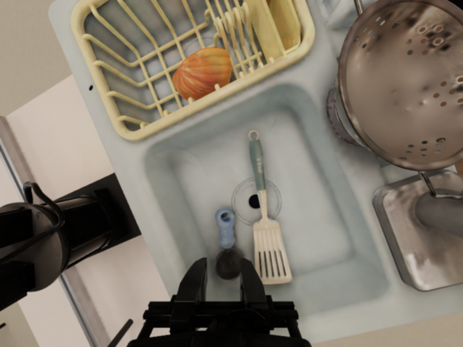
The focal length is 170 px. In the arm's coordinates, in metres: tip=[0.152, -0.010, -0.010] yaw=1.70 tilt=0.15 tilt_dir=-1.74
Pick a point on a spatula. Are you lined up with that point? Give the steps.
Spatula: at (264, 229)
Where the gripper would land: (230, 245)
Offset right in the image ≈ 0.039 m
Offset up in the image ≈ 0.015 m
Image right, in the arm's axes = (cos(yaw), sin(yaw)) = (cos(1.70), sin(1.70)) = (-0.129, 0.992)
Image up, in the arm's axes = (-sin(yaw), cos(yaw)) = (-0.992, -0.129)
Move = offset right · image right + offset up · image up = 0.039 · (-0.129, 0.992) + 0.015 · (-0.992, -0.129) = (-0.020, 0.037) m
Target = tip + move = (0.152, -0.010) + (-0.020, 0.037) = (0.132, 0.027) m
Length of the move = √((-0.020)² + 0.037²) = 0.042 m
Lined up (within 0.02 m)? 0.042 ≥ 0.02, so no
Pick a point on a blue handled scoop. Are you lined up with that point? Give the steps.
Blue handled scoop: at (229, 271)
Where the gripper would land: (230, 245)
Offset right in the image ≈ -0.004 m
Offset up in the image ≈ -0.041 m
Image right, in the arm's axes = (cos(yaw), sin(yaw)) = (cos(1.70), sin(1.70)) = (-0.129, 0.992)
Image up, in the arm's axes = (-sin(yaw), cos(yaw)) = (-0.992, -0.129)
Move = offset right · image right + offset up · image up = -0.004 · (-0.129, 0.992) + (-0.041) · (-0.992, -0.129) = (0.041, 0.001) m
Target = tip + move = (0.152, -0.010) + (0.041, 0.001) = (0.193, -0.009) m
Length of the move = √(0.041² + 0.001²) = 0.041 m
Lined up (within 0.02 m)? 0.041 ≥ 0.02, so no
